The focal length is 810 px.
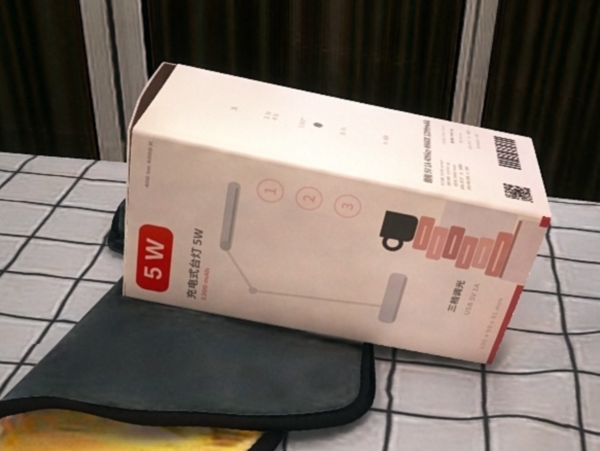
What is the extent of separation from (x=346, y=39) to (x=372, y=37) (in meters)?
0.04

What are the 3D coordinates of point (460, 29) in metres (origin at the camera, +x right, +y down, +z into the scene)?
(0.215, -0.263, 1.072)

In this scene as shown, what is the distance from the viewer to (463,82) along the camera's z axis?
3.645ft

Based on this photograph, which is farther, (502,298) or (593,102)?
(593,102)

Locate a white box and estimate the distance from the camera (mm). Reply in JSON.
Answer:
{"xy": [332, 182], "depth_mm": 373}

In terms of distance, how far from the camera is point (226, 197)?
38.5cm

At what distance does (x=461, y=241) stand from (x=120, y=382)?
0.559 feet

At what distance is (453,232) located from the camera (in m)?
0.38

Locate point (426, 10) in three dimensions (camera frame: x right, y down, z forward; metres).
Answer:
(0.161, -0.273, 1.017)

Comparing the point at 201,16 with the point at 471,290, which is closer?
the point at 471,290

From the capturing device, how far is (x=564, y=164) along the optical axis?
3.395 feet

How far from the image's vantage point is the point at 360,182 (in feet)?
1.22

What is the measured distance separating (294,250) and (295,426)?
8.4 centimetres

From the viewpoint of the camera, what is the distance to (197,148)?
373mm

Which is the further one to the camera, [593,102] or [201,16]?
[593,102]

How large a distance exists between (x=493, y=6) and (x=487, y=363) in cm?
72.7

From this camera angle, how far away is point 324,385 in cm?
39.6

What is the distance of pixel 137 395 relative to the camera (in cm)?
36.8
